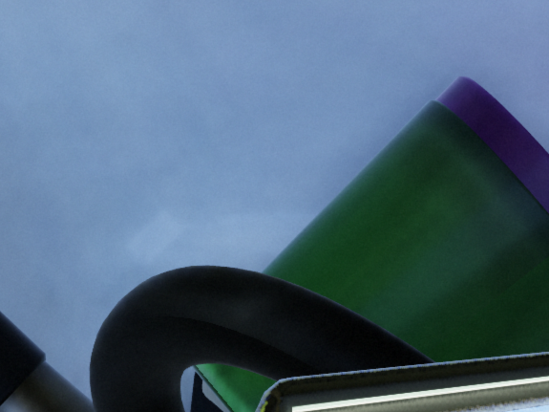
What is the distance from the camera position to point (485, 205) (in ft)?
2.68

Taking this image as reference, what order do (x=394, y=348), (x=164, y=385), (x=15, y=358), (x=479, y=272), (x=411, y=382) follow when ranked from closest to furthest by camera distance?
(x=411, y=382) → (x=394, y=348) → (x=164, y=385) → (x=15, y=358) → (x=479, y=272)

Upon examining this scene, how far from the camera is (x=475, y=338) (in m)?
0.82

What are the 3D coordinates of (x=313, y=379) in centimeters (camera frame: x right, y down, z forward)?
(0.5, 2.1, 39.6)

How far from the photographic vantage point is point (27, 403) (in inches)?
27.90

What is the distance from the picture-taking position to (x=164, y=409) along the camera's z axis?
25.78 inches

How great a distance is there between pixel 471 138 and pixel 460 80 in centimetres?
2.5

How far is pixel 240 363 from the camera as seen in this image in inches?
23.62

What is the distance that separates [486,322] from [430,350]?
0.01 meters

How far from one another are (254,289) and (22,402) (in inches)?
4.96

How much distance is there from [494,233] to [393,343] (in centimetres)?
23.6

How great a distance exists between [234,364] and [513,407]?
0.22 meters

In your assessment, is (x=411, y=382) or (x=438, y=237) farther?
(x=438, y=237)

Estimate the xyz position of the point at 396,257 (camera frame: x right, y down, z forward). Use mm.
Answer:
(30, 13, 819)

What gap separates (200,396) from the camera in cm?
89.1

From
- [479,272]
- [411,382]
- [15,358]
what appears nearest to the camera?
[411,382]

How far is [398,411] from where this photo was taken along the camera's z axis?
39.0 centimetres

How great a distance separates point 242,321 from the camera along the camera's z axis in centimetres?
59.3

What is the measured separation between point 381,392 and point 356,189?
0.45 meters

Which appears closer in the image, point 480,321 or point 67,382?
point 67,382

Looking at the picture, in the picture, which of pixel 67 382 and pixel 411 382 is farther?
pixel 67 382

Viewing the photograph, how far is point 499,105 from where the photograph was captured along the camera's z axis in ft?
2.71

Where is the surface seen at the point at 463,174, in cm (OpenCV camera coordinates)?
(4.7, -0.8, 82.0)
